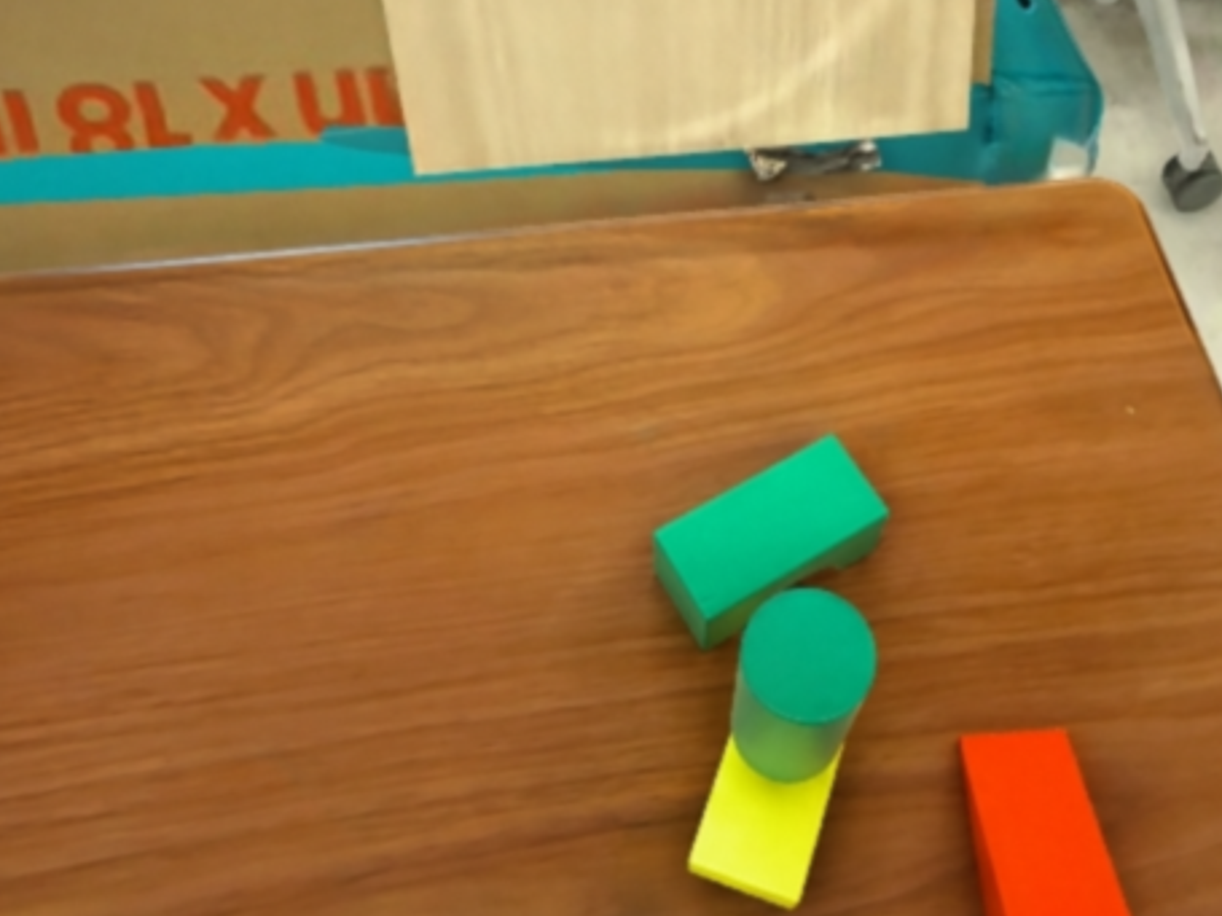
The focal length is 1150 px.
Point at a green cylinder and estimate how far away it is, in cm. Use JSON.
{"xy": [785, 721], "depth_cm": 24.4}
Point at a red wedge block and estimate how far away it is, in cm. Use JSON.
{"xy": [1008, 799], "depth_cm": 30.0}
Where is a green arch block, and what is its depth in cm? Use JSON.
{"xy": [836, 514], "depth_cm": 31.9}
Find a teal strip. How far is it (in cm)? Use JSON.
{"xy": [135, 184], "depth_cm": 42.1}
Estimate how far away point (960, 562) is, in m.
0.344
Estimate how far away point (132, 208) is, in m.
0.425
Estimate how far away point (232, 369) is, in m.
0.364
